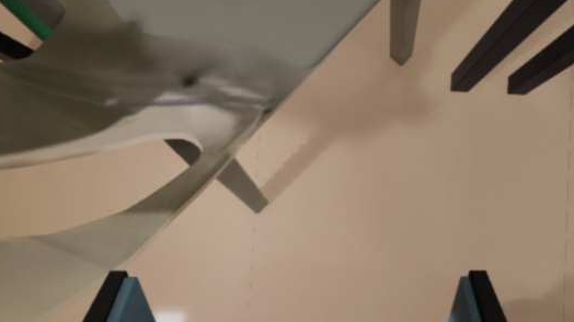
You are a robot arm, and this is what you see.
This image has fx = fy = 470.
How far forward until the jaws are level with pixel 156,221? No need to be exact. 0.19 m
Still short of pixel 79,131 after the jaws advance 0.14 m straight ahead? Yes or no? yes
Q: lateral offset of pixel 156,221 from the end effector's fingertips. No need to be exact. left 0.13 m
